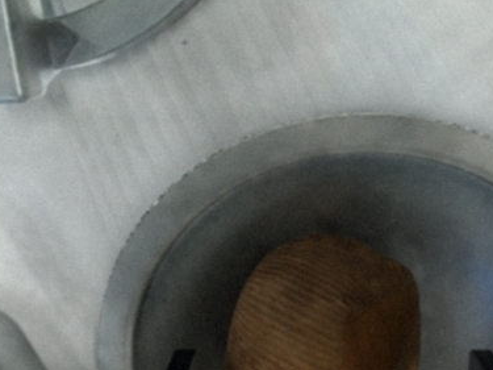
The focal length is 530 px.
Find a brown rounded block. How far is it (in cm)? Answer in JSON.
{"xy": [335, 336], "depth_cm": 15.0}
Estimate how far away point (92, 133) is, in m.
0.152
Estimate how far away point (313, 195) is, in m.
0.205
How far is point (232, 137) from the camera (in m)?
0.150
